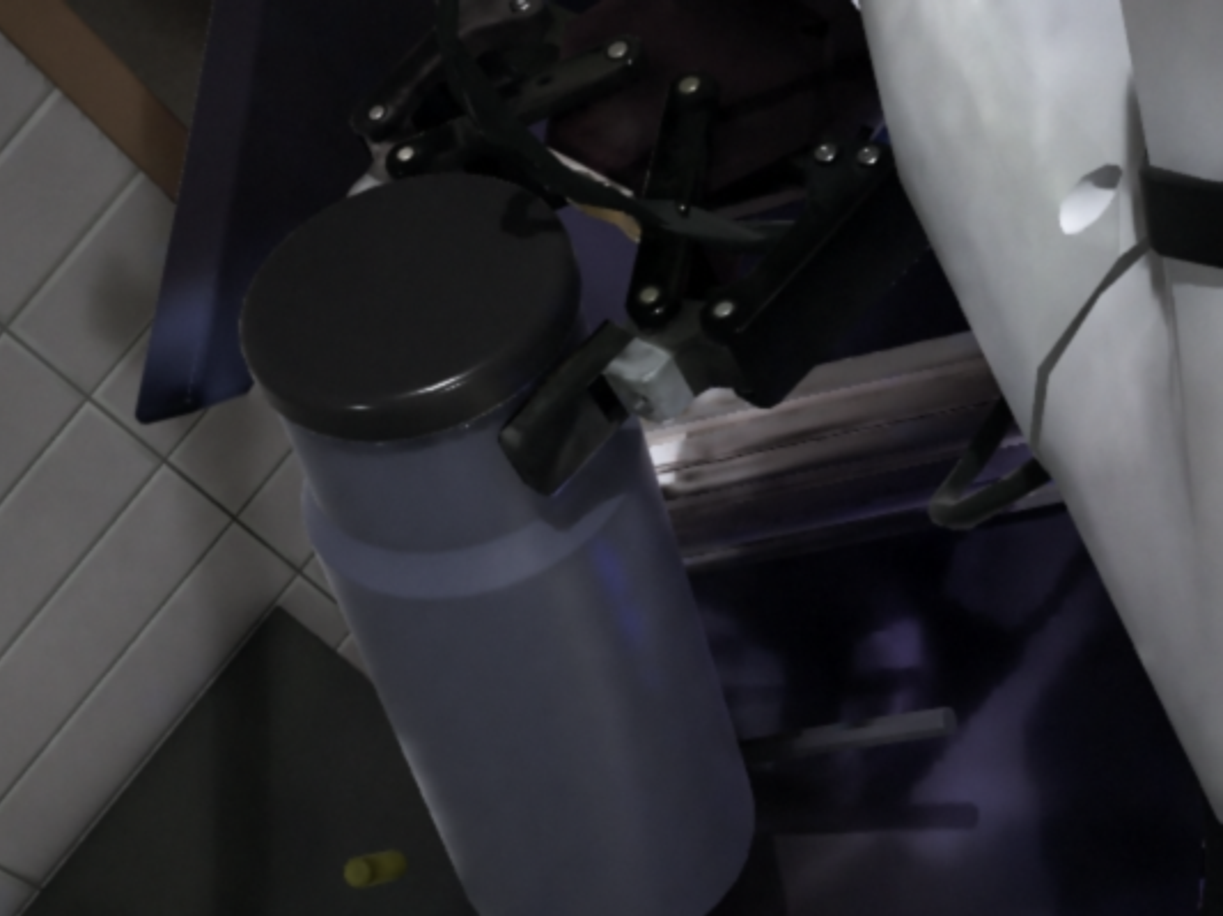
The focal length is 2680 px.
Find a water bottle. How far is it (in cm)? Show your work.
Location: (487, 600)
Edges: (346, 620), (665, 506)
Span in the image = √((665 − 346)² + (620 − 506)²) = 339 px
Physical span ≈ 8.0 cm
Depth = focal length × physical span ÷ span in the image = 2680 × 8.0 ÷ 339 = 63.2 cm
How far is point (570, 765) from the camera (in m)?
0.654
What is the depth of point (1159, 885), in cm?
74.9
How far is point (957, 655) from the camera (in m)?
0.805
